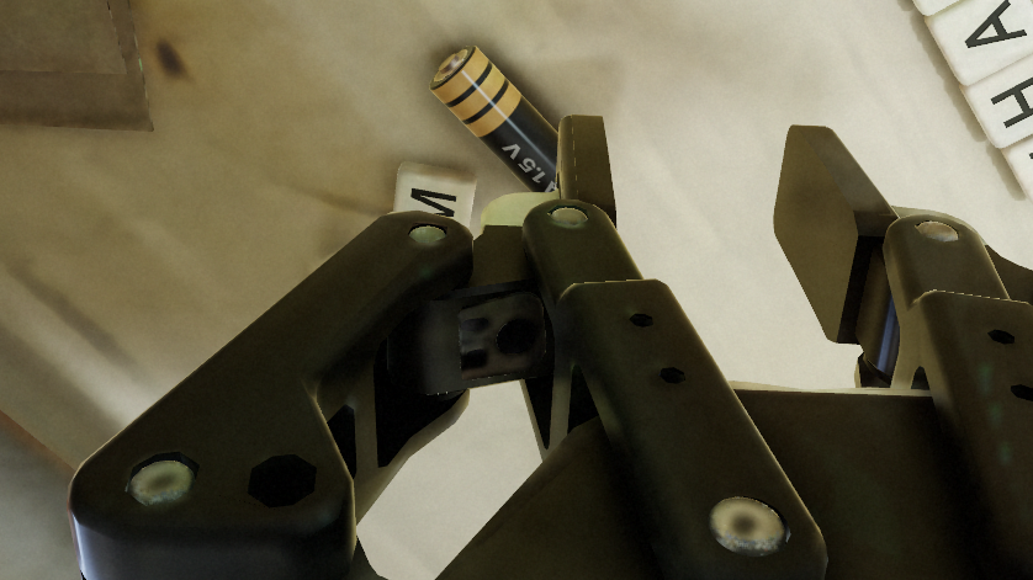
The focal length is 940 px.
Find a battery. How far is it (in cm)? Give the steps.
Position in the image: (497, 106)
Endpoints: (482, 142), (526, 99)
Size in the image = √((526 − 482)² + (142 − 99)²) = 62 px
Actual size ≈ 1.4 cm
Depth = focal length × actual size ÷ size in the image = 940 × 1.4 ÷ 62 = 21.2 cm
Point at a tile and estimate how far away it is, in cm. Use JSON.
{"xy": [967, 31], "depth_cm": 19.8}
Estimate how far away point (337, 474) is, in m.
0.080
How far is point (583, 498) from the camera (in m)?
0.082
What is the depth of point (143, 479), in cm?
7.8
